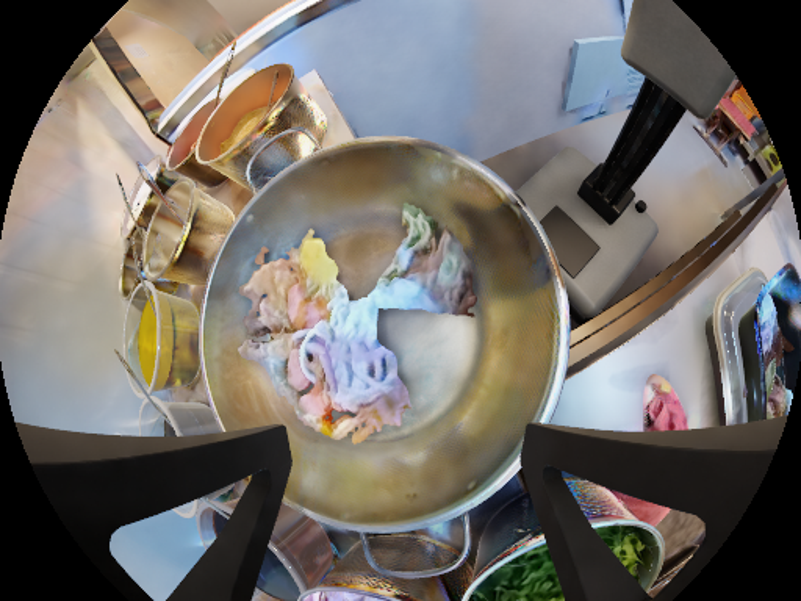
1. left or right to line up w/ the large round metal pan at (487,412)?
Should be right.
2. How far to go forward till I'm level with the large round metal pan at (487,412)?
About 0.129 metres.
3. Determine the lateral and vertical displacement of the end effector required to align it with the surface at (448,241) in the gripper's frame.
The gripper should go 0.040 metres right and 0.080 metres up.
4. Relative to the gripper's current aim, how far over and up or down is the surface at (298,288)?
Correction is 0.115 metres left and 0.037 metres up.
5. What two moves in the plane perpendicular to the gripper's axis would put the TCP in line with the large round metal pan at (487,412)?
Go 0.068 metres right and 0.058 metres down.
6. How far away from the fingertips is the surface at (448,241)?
It's 0.199 metres.
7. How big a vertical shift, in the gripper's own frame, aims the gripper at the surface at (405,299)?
About 0.029 metres up.
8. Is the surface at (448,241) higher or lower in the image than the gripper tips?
In the image, the surface at (448,241) appears higher than the gripper tips.
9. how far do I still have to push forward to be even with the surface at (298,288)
It's 0.229 metres.
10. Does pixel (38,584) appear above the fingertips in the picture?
No.
